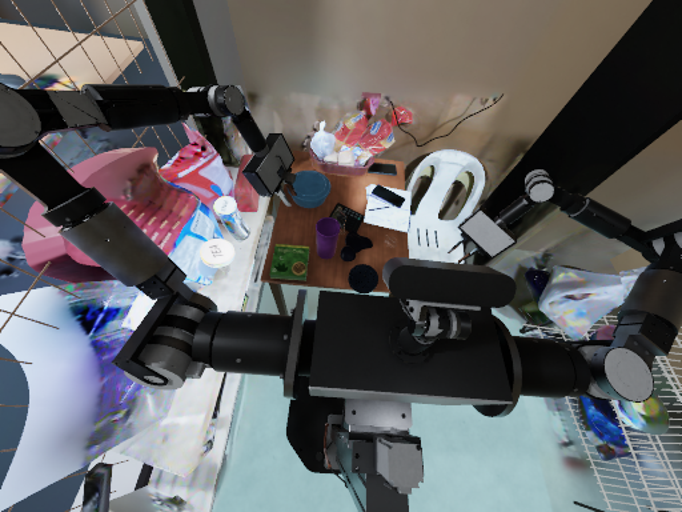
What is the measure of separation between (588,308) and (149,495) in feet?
6.037

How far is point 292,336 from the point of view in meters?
0.456

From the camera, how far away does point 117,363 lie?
0.423 m

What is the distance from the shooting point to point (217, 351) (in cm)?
47.4

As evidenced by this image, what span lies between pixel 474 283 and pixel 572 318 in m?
1.474

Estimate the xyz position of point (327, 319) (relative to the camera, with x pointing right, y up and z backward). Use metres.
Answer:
(-0.025, -0.111, -0.458)

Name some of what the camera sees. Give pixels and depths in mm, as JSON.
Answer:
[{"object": "black calculator", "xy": [352, 224], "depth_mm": 1157}, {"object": "small cylindrical container", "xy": [241, 228], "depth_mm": 774}, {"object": "black ridged disc", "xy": [366, 275], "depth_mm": 1028}, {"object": "open white notebook", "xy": [380, 218], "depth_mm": 1201}]

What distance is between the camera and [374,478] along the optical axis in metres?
0.499

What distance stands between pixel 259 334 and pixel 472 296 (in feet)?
1.209

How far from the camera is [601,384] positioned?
503 mm

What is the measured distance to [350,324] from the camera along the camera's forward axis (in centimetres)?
45.7

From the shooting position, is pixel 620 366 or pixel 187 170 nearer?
pixel 620 366

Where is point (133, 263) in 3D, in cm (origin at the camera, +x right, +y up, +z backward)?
(-35.5, -1.3, -44.7)

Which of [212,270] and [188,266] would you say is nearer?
[188,266]

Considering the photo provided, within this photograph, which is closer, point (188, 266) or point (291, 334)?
point (291, 334)

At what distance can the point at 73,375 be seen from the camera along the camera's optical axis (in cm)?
46.9

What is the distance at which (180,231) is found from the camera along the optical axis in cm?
61.0

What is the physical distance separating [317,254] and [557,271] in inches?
54.74
